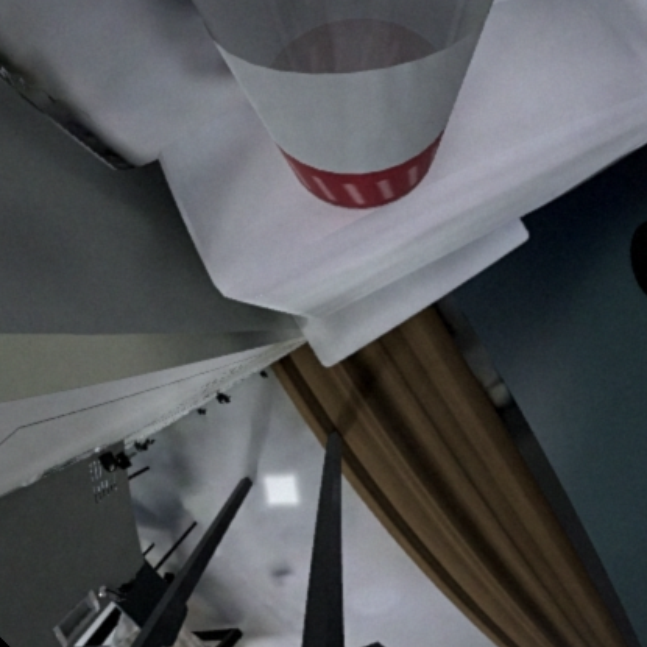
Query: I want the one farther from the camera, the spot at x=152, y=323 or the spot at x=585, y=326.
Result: The spot at x=585, y=326.
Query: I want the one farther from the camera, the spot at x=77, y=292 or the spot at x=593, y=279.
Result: The spot at x=593, y=279.
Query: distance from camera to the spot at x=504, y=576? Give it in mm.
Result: 1280 mm.
